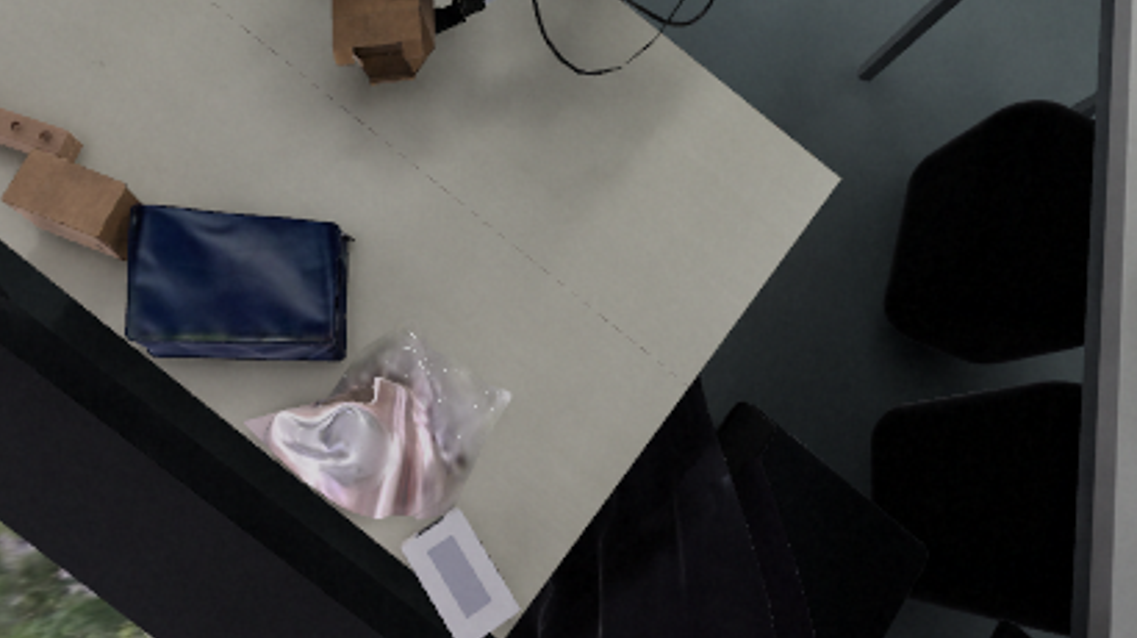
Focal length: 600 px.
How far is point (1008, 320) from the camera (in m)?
1.386
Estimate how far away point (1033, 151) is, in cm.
139.0
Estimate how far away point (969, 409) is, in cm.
131.0
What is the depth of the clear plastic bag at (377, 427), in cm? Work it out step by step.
Real span: about 20.7 cm
Endpoints: (325, 496), (435, 352)
Apparent span = sqrt((435 - 325)^2 + (496 - 352)^2) = 181 px
Distance = focal length * real span / apparent span = 600 * 20.7 / 181 = 68.6 cm
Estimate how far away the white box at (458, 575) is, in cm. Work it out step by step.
Real span: about 12.7 cm
Endpoints: (427, 524), (491, 629)
Apparent span = sqrt((491 - 427)^2 + (629 - 524)^2) = 123 px
Distance = focal length * real span / apparent span = 600 * 12.7 / 123 = 62.0 cm
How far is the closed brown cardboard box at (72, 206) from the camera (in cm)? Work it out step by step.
Real span: about 7.6 cm
Endpoints: (61, 235), (87, 169)
Apparent span = sqrt((87 - 61)^2 + (235 - 169)^2) = 71 px
Distance = focal length * real span / apparent span = 600 * 7.6 / 71 = 64.2 cm
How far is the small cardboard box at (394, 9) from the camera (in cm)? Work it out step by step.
Real span: about 11.6 cm
Endpoints: (333, 9), (434, 9)
Apparent span = 434 - 333 = 101 px
Distance = focal length * real span / apparent span = 600 * 11.6 / 101 = 68.9 cm
